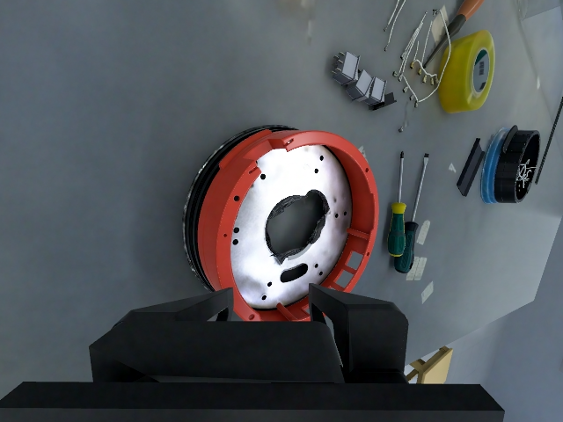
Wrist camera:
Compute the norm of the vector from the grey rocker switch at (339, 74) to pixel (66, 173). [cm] 30.5 cm.
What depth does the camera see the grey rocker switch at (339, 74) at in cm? 28.8 cm.
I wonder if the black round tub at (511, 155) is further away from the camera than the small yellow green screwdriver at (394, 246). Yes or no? Yes.
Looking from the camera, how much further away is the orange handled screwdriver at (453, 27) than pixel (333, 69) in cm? 10.8 cm.
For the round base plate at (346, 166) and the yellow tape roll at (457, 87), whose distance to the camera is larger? The yellow tape roll.
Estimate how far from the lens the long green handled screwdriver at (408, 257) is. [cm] 45.7 cm.
